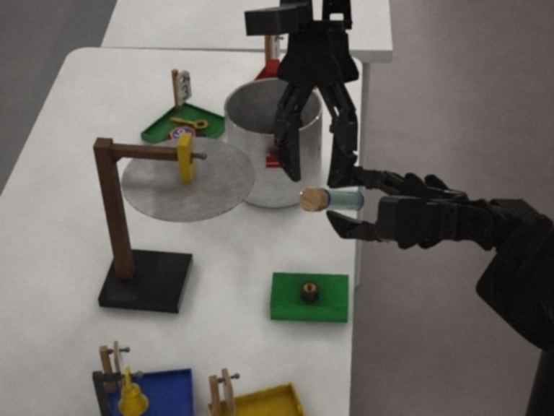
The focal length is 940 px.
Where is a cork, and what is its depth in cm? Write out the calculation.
Position in the image: (316, 197)
Edges: (300, 199), (328, 199)
Size in the image = 328 − 300 = 28 px
Real size ≈ 3.5 cm
Distance = focal length × real size ÷ size in the image = 940 × 3.5 ÷ 28 = 117.5 cm
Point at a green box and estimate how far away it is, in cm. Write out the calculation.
Position in the image: (329, 302)
Edges: (270, 296), (348, 298)
Size in the image = √((348 − 270)² + (298 − 296)²) = 78 px
Real size ≈ 11.2 cm
Distance = focal length × real size ÷ size in the image = 940 × 11.2 ÷ 78 = 135.0 cm
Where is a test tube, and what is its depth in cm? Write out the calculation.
Position in the image: (352, 204)
Edges: (343, 210), (344, 189)
Size in the image = √((344 − 343)² + (210 − 189)²) = 21 px
Real size ≈ 2.7 cm
Distance = focal length × real size ÷ size in the image = 940 × 2.7 ÷ 21 = 120.9 cm
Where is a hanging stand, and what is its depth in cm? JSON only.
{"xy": [144, 290], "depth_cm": 139.0}
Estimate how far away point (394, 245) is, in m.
2.55
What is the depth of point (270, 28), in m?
1.02
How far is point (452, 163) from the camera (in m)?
2.81
